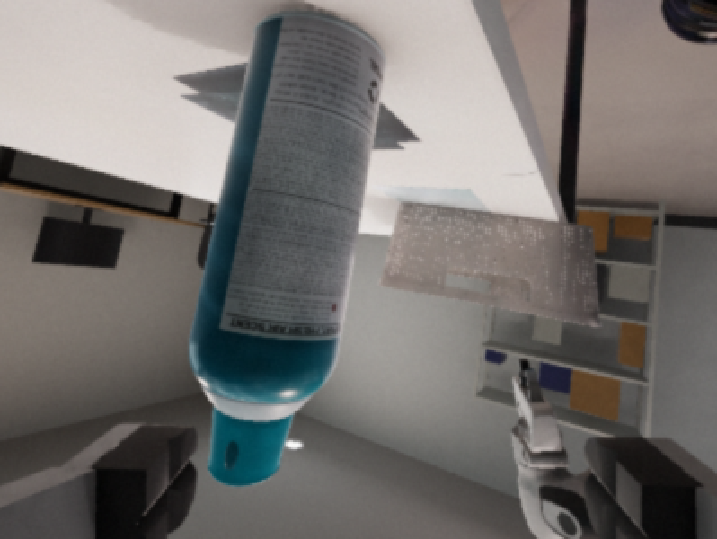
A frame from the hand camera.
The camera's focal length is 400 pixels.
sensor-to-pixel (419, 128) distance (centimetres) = 26.7
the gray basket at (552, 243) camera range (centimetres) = 52.0
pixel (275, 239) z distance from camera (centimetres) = 15.4
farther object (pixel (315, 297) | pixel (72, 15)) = pixel (72, 15)
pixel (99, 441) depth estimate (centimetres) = 7.9
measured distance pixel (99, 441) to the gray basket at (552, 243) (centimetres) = 54.2
